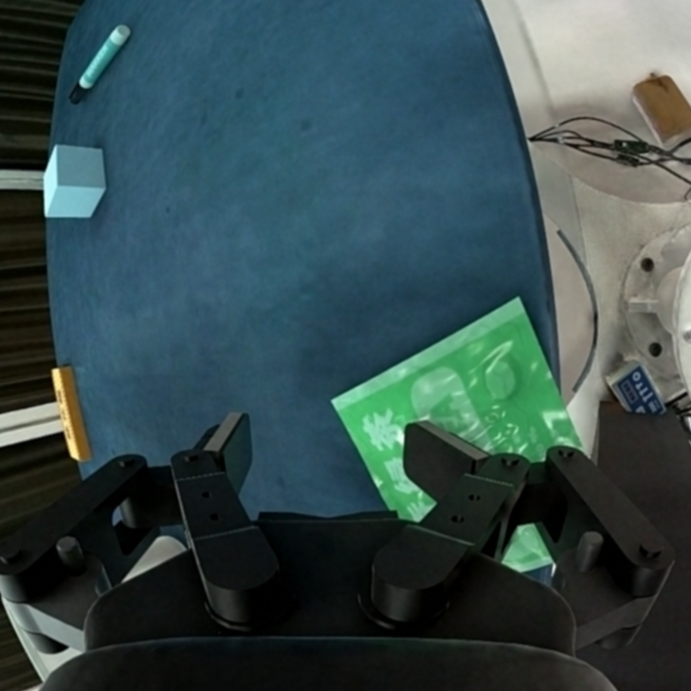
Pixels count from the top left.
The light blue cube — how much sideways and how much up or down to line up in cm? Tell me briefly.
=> Slide 22.8 centimeters to the left and 14.9 centimeters up.
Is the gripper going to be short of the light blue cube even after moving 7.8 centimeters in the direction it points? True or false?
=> true
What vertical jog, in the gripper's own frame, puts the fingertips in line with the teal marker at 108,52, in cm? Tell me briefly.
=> Move 29.9 centimeters up.
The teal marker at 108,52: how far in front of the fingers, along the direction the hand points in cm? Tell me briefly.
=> 18.8 centimeters from the fingertips.
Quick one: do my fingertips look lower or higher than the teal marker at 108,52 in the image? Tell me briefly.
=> The fingertips are lower in the image.
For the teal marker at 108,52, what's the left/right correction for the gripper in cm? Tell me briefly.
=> It's 22.6 centimeters to the left.
